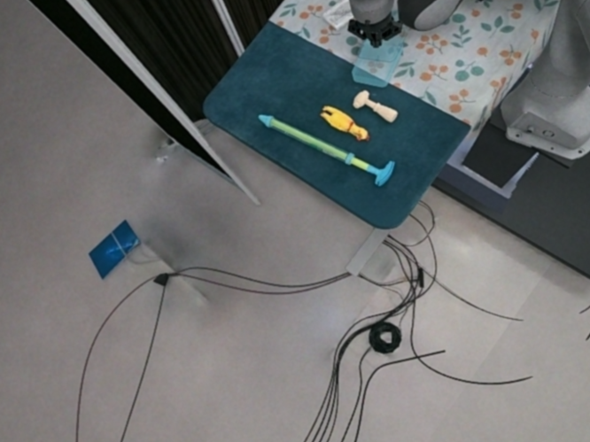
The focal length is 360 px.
the spot at pixel [547, 227] observed depth: 53.2 inches
the flat blue rectangle near [115, 253] depth: 70.8 inches
sensor-to-toy water pump near [278, 124] distance: 39.8 inches
est. distance the yellow rubber chicken toy near [344, 123] to the beige wooden toy hammer near [386, 111]: 4.6 inches
less depth (the spot at pixel [302, 67] vs the spot at pixel [587, 264]): the spot at pixel [302, 67]
straight-line distance the flat blue rectangle near [115, 253] to the spot at pixel [376, 13]: 64.5 inches
the beige wooden toy hammer near [386, 111] observed depth: 37.7 inches
